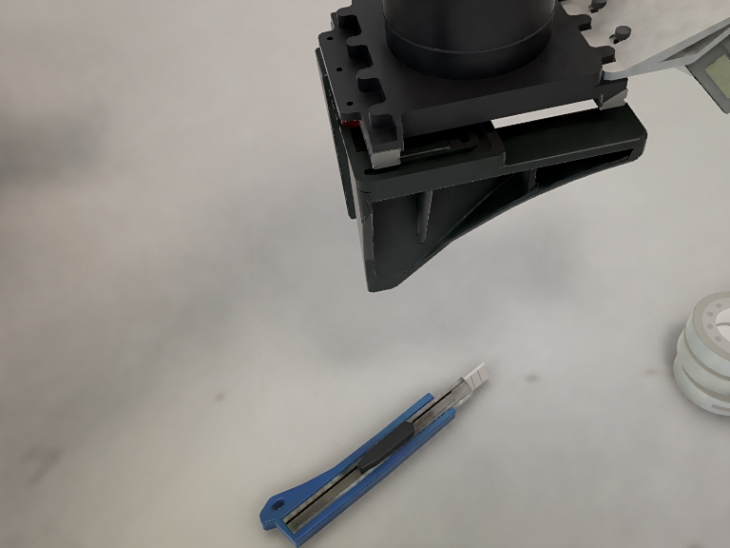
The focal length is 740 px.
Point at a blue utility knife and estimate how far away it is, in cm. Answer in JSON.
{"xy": [409, 433], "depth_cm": 37.9}
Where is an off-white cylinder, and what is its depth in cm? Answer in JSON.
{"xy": [688, 385], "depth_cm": 39.8}
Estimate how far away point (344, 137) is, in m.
0.254
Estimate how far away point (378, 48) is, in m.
0.256
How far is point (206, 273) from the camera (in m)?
0.468
